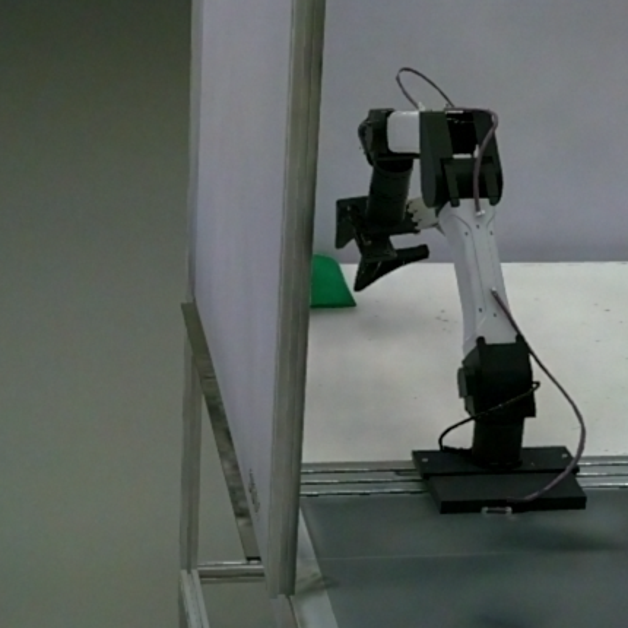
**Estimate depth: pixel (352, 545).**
Pixel (352, 545) sits about 2.26 metres away.

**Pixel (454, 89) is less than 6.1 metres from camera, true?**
yep

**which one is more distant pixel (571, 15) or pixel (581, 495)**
The farther one is pixel (571, 15).

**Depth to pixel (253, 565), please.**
It's 3.41 metres away.

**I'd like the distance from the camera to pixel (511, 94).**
About 3.11 metres from the camera.

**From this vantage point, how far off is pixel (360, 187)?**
Its depth is about 3.12 metres.

